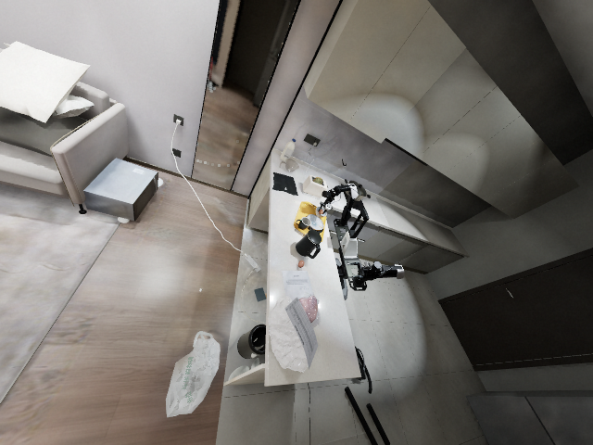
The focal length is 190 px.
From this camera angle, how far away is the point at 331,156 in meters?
2.322

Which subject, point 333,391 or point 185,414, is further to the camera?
point 333,391

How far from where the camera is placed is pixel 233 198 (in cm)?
263.6

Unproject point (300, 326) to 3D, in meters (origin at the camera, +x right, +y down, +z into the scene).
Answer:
(0.022, 0.552, 1.021)

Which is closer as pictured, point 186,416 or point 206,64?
point 186,416

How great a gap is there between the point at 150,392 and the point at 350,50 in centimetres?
264.1

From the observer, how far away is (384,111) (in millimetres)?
1627

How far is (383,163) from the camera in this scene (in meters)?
2.457

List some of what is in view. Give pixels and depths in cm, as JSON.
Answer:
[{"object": "bagged pink meat", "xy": [308, 304], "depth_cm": 121.8}, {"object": "white printed paper", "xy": [293, 283], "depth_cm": 129.3}, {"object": "white plastic bag", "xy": [286, 347], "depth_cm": 97.0}, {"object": "black kettle", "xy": [307, 243], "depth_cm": 139.5}, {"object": "black cloth", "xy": [282, 181], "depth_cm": 194.5}, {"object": "toaster", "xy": [309, 183], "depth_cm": 192.8}]

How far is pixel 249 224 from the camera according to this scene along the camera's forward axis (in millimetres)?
2300

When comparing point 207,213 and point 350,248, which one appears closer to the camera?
point 350,248

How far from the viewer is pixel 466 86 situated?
5.016 feet

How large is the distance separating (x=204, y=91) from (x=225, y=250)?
5.070ft

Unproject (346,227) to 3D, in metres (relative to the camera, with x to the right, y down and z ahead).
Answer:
(0.546, 0.055, 2.085)

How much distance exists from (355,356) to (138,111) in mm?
2729

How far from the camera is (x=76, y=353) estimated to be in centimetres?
122.0

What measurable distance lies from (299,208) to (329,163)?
929mm

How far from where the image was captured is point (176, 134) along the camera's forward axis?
2023mm
